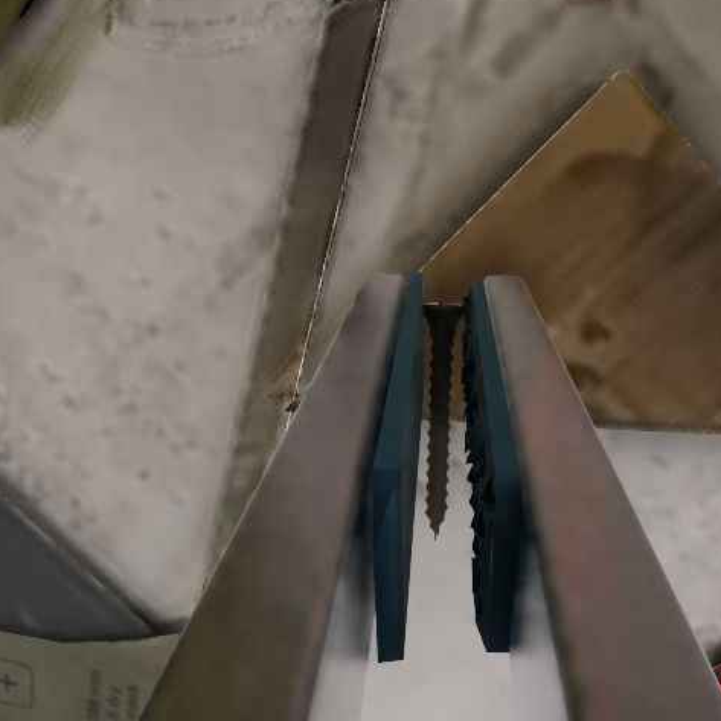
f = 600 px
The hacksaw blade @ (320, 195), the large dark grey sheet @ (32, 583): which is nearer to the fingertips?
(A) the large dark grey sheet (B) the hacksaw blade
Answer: (B) the hacksaw blade
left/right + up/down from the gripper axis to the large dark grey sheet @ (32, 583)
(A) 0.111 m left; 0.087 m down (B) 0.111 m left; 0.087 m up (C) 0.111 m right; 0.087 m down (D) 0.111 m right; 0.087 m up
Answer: (A) 0.111 m left; 0.087 m down
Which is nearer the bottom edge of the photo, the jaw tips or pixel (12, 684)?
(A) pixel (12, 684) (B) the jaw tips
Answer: (A) pixel (12, 684)
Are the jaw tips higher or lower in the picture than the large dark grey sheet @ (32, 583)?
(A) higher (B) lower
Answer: (A) higher
